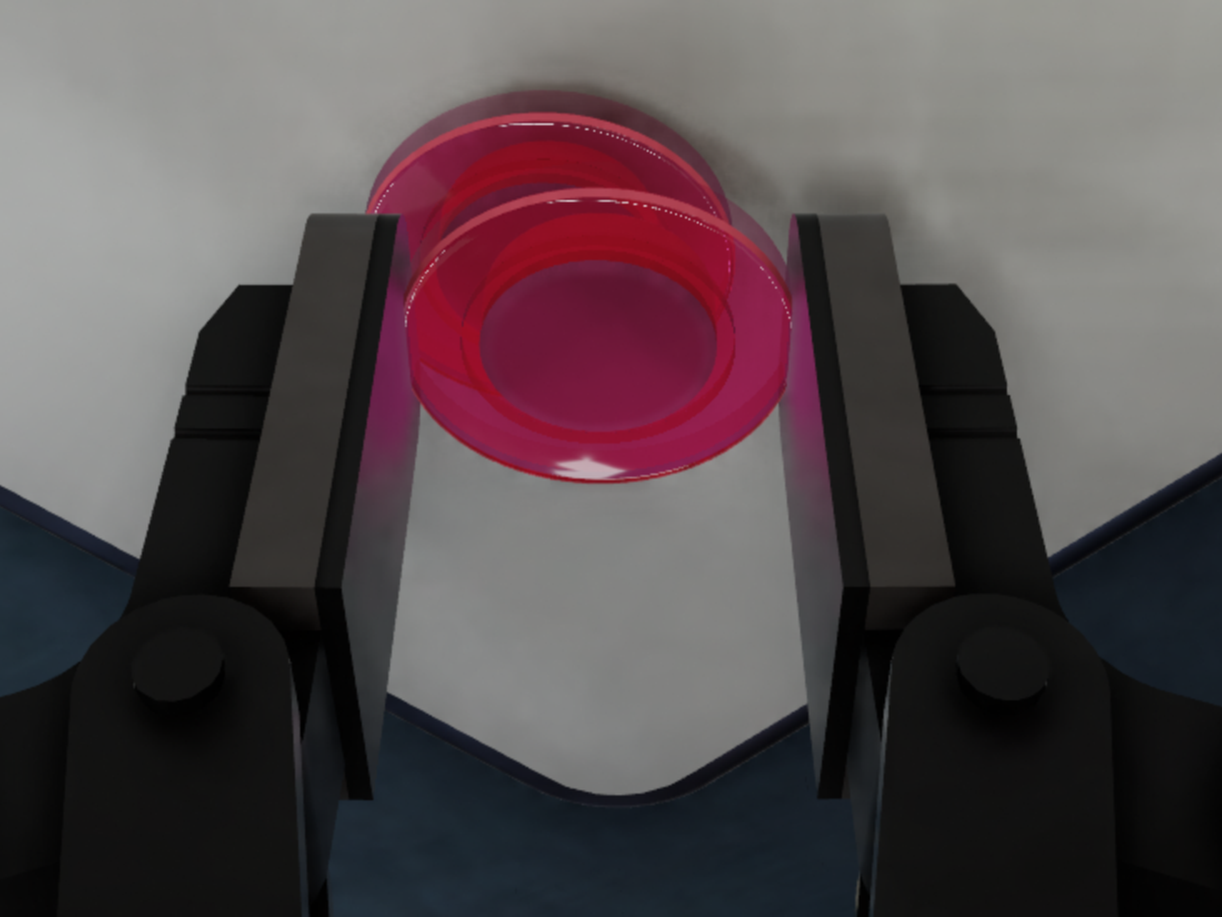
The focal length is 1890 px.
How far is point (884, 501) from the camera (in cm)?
11.6
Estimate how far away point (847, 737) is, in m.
0.121
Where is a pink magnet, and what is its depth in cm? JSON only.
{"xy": [604, 300], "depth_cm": 13.8}
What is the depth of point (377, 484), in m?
0.126
